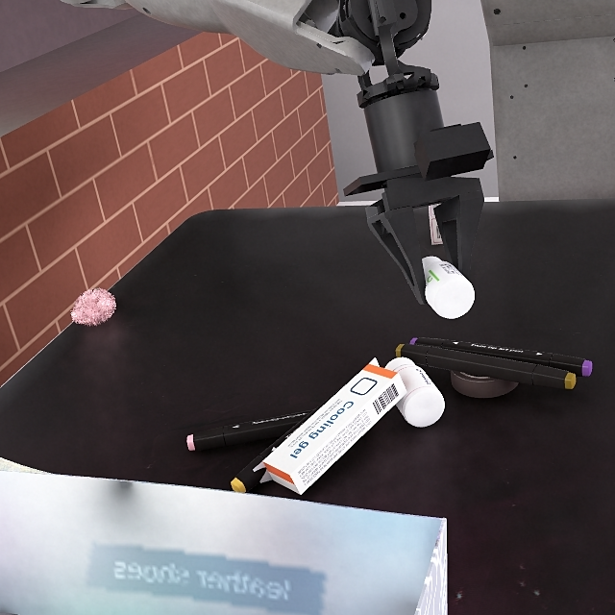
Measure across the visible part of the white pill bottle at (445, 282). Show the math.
Actual size ≈ 3.3 cm
Opposite edges: (427, 302), (458, 270)
Size in the image = √((458 − 427)² + (302 − 270)²) = 45 px
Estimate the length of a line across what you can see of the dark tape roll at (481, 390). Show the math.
Actual size ≈ 4.6 cm
Opposite edges: (451, 381), (508, 392)
Size in the image = √((508 − 451)² + (392 − 381)²) = 58 px
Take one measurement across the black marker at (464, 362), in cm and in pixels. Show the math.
Actual size ≈ 15.1 cm
Opposite edges: (396, 351), (575, 381)
Size in the image = √((575 − 396)² + (381 − 351)²) = 181 px
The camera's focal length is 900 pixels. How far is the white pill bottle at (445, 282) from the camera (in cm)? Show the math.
Depth = focal length × actual size / size in the image = 900 × 3.3 / 45 = 66.0 cm
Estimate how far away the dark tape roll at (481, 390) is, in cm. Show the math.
Depth = focal length × actual size / size in the image = 900 × 4.6 / 58 = 71.4 cm
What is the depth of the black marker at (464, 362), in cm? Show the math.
Depth = focal length × actual size / size in the image = 900 × 15.1 / 181 = 75.1 cm
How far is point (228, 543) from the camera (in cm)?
51.2
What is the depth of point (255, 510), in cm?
49.8
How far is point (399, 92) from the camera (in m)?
0.67
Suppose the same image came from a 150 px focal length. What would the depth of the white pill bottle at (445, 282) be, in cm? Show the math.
Depth = focal length × actual size / size in the image = 150 × 3.3 / 45 = 11.0 cm
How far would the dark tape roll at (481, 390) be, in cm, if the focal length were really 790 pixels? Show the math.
Depth = focal length × actual size / size in the image = 790 × 4.6 / 58 = 62.7 cm
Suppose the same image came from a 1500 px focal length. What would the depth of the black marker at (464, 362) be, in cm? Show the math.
Depth = focal length × actual size / size in the image = 1500 × 15.1 / 181 = 125.1 cm
